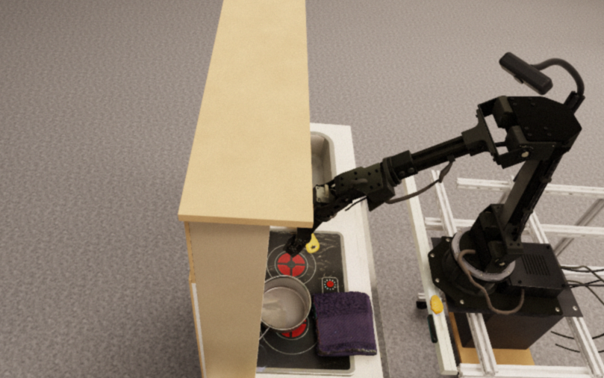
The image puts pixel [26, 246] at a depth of 154.9 cm.
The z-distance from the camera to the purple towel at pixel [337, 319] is 78.4 cm.
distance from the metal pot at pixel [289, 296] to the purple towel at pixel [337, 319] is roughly 9.3 cm
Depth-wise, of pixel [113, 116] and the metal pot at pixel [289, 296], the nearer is the metal pot at pixel [289, 296].
